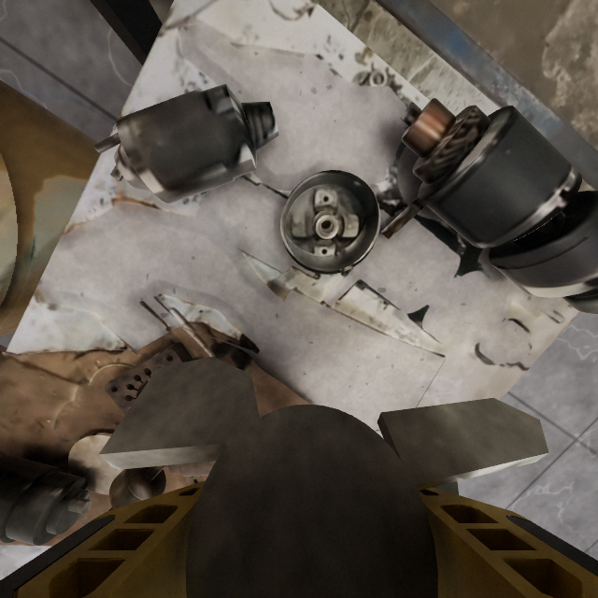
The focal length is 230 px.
<question>the dark grey cylinder located at (159, 140) further from lens than the round metal cup located at (315, 209)
1: No 2: Yes</question>
<answer>1: No</answer>
<question>Of pixel (199, 458) and the motor armature assembly located at (494, 160), which is a longer way from the camera?
1: the motor armature assembly located at (494, 160) 2: pixel (199, 458)</question>
<answer>1: the motor armature assembly located at (494, 160)</answer>
<question>am i right that pixel (547, 533) is further from camera than pixel (159, 147)
1: Yes 2: No</question>
<answer>2: No</answer>
<question>Please estimate how far the dark grey cylinder located at (159, 140) lies from pixel (159, 147).</question>
<answer>3 millimeters</answer>
<question>how much deeper in the frame is pixel (79, 456) than pixel (384, 518)
1: 81 millimeters 2: 143 millimeters</question>
<answer>2: 143 millimeters</answer>
<question>What's the spatial distance between the motor armature assembly located at (494, 160) and the round metal cup located at (315, 209)?
1: 193 millimeters 2: 61 millimeters 3: 109 millimeters</question>
<answer>3: 109 millimeters</answer>
<question>Please compute the straight-line distance between pixel (199, 458) and pixel (79, 456).
1: 112 millimeters 2: 217 millimeters</question>
<answer>2: 217 millimeters</answer>
